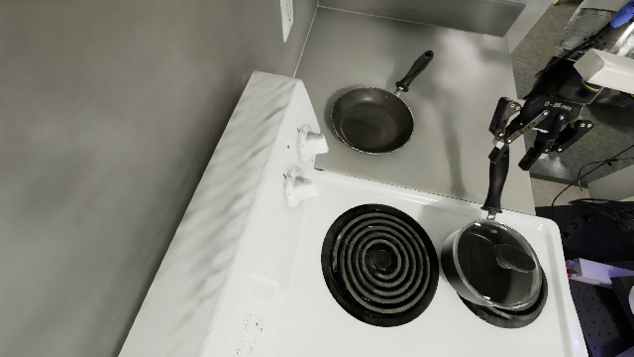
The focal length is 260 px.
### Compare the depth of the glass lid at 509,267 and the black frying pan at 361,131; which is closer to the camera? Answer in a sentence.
Looking at the glass lid at 509,267 and the black frying pan at 361,131, what sits nearer the lens is the glass lid.

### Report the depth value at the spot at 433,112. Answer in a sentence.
From the lens, the spot at 433,112 is about 69.6 cm away.

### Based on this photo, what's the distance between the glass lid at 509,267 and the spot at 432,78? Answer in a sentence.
As the crow flies, the glass lid at 509,267 to the spot at 432,78 is 54.2 cm.

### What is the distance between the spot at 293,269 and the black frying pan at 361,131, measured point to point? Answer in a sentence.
Measured point to point, the spot at 293,269 and the black frying pan at 361,131 are 36.3 cm apart.

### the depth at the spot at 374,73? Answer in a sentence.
The camera sees the spot at 374,73 at a depth of 74.8 cm.

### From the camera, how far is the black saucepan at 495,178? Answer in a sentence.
The black saucepan at 495,178 has a depth from the camera of 50.4 cm.

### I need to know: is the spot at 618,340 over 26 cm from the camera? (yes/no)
Yes

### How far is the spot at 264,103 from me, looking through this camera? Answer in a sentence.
Seen from the camera, the spot at 264,103 lies at a depth of 33.8 cm.

